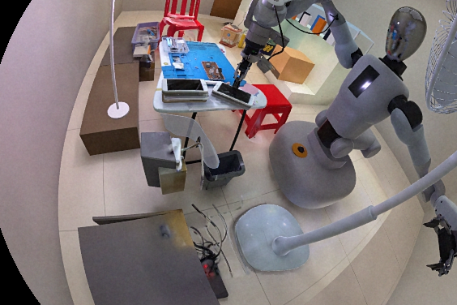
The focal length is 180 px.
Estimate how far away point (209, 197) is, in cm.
86.1
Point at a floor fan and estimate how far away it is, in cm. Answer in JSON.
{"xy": [267, 247], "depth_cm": 74.2}
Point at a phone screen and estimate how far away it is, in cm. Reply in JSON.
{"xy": [187, 86], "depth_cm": 55.5}
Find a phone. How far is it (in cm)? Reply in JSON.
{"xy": [223, 89], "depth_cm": 64.0}
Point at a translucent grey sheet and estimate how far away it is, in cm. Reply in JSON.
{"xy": [178, 126], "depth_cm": 57.0}
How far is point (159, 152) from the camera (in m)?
0.489
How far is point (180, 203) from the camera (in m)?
0.787
